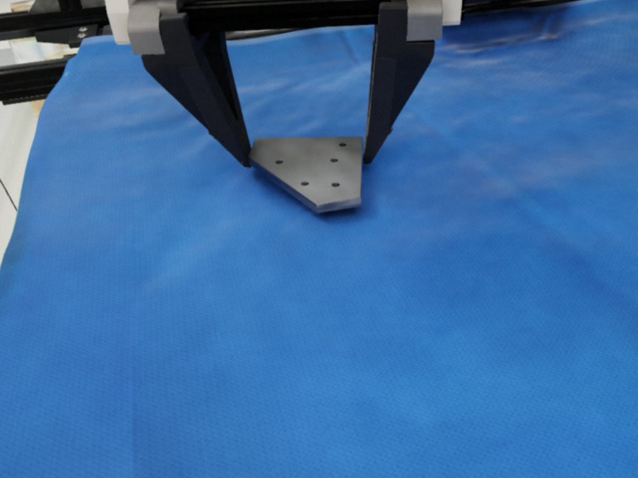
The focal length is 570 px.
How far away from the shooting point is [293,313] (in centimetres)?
22.4

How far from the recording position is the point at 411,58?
24.0cm

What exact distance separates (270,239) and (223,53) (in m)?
0.10

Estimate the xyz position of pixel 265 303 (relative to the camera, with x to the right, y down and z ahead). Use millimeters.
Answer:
(-22, 26, 230)

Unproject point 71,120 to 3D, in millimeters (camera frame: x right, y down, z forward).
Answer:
(-165, -79, 385)

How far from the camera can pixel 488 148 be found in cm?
32.5

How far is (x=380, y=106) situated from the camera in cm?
26.6

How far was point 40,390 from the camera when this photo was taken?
200 millimetres

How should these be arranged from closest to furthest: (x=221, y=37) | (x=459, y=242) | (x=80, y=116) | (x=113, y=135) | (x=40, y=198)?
1. (x=459, y=242)
2. (x=221, y=37)
3. (x=40, y=198)
4. (x=113, y=135)
5. (x=80, y=116)

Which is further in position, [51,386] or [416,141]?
[416,141]

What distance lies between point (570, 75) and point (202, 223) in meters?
0.29

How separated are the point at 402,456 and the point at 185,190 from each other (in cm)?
19.0

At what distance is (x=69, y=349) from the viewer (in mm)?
216

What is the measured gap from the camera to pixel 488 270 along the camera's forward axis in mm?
238

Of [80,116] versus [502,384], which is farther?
[80,116]

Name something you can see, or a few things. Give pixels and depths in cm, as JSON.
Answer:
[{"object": "plate", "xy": [327, 175], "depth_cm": 28.4}]

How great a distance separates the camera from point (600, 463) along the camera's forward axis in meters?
0.17

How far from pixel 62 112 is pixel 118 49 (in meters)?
0.07
